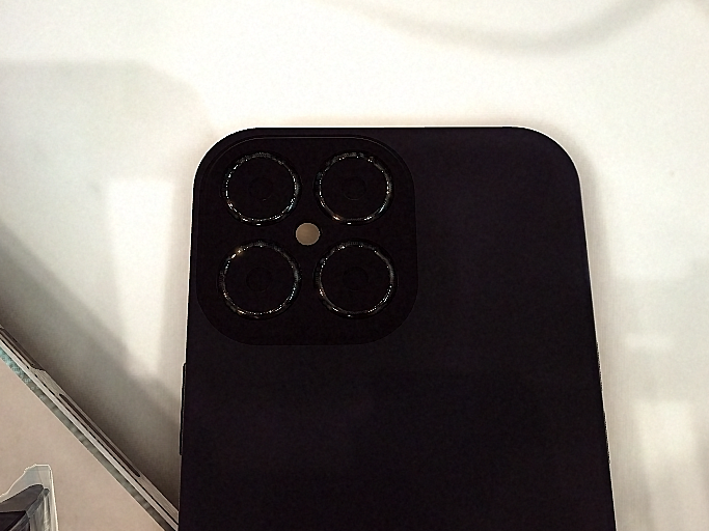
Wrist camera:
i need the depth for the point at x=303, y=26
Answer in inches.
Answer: The point at x=303, y=26 sits about 8.3 inches away.
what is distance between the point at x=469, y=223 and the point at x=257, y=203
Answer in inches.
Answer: Roughly 1.7 inches in a straight line.
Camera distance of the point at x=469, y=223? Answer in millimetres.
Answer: Maybe 181 millimetres.
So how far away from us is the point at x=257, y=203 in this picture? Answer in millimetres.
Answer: It's 180 millimetres away.
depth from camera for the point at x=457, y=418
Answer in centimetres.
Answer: Approximately 16.8 centimetres.
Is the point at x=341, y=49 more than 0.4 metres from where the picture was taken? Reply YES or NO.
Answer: NO
